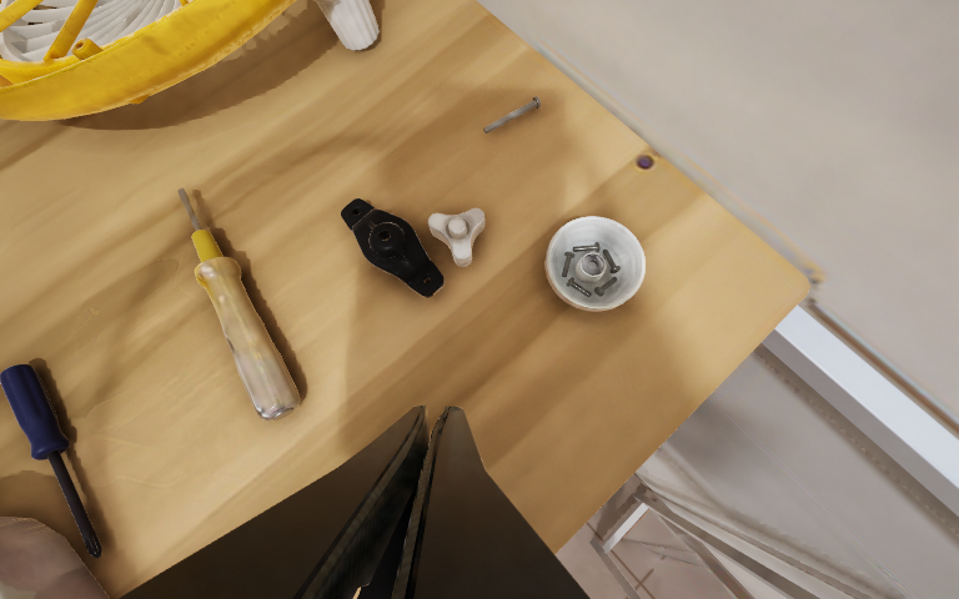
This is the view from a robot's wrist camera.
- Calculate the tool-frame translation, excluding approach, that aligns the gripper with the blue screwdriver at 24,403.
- left 17 centimetres; down 3 centimetres
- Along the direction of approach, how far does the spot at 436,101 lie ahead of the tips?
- 14 centimetres
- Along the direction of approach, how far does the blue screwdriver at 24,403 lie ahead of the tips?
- 5 centimetres
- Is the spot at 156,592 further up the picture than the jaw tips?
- no
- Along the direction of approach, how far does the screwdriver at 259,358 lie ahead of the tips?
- 5 centimetres
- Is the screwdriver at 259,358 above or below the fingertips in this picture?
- above
